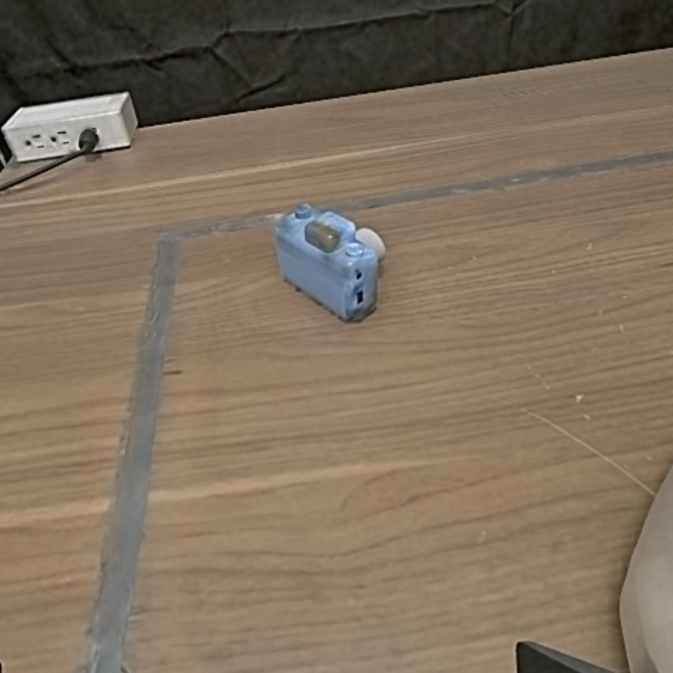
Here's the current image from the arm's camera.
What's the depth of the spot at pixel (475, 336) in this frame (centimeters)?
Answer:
34.7 cm
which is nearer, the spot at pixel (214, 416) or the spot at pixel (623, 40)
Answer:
the spot at pixel (214, 416)
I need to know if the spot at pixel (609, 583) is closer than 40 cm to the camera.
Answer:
yes
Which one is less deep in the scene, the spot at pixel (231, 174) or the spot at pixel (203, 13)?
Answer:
the spot at pixel (231, 174)
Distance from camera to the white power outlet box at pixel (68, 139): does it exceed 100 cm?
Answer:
no
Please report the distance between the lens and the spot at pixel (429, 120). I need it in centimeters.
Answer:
56.9 cm
